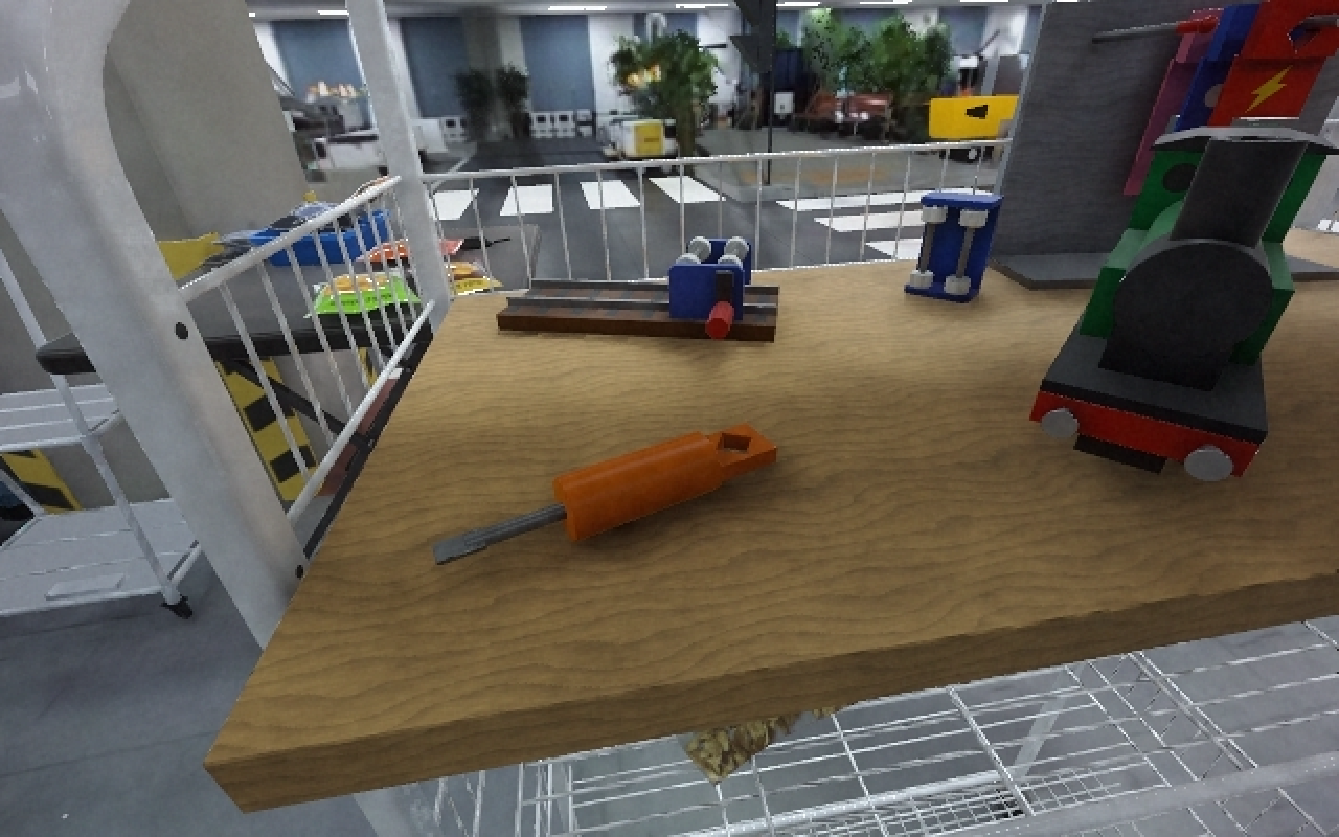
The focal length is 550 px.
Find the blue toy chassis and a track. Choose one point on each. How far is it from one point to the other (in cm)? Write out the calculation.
Blue toy chassis: pixel (971, 224), depth ≈ 30.1 cm
Track: pixel (693, 300), depth ≈ 28.3 cm
Difference across the image ≈ 15.9 cm
Depth difference = 30.1 − 28.3 = 1.8 cm
Distance = √(difference across the image² + depth difference²) = √(15.9² + 1.8²) = 16.0 cm
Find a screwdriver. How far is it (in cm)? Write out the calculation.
Pixel: (681, 459)
Edge pixels: (433, 553), (768, 441)
Size in pixels = √((768 − 433)² + (553 − 441)²) = 353 px
Physical size ≈ 10.5 cm
Distance from the camera = focal length × physical size / size in pixels = 550 × 10.5 / 353 = 16.4 cm
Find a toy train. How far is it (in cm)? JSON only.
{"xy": [1139, 425], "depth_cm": 15.1}
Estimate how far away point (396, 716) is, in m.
0.118
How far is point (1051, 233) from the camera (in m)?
0.372
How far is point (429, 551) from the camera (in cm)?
16.1
